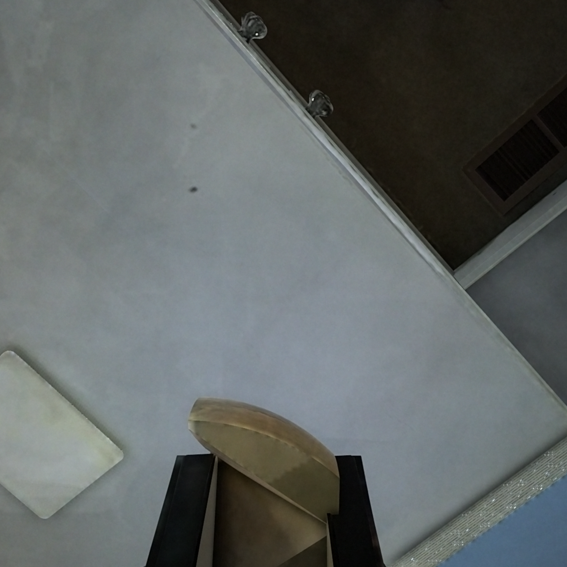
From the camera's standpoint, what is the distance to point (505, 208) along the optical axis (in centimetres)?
126.5

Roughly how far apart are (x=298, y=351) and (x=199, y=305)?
3.4cm

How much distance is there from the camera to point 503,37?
3.817ft

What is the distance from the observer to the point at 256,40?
1172mm

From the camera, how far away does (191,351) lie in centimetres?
19.5

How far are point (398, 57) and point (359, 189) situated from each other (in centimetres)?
109.4

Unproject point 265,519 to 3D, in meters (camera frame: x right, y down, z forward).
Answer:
(-0.003, 0.040, 0.105)

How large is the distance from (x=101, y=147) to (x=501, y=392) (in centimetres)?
14.2

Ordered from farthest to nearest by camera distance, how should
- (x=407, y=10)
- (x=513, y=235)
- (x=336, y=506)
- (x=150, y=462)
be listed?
(x=513, y=235) > (x=407, y=10) > (x=150, y=462) > (x=336, y=506)

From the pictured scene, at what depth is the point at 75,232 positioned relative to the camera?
0.601 feet

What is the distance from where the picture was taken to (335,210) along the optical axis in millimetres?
180

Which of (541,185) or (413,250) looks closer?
(413,250)

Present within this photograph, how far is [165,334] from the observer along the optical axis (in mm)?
193

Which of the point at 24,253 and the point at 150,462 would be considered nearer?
the point at 24,253

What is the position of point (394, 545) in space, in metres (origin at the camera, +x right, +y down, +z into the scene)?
(0.039, 0.091, 0.217)

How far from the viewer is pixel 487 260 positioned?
1.24m

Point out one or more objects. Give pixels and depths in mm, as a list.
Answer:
- off-white rectangular slab [20,458]: 205 mm

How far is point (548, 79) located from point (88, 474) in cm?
121.8
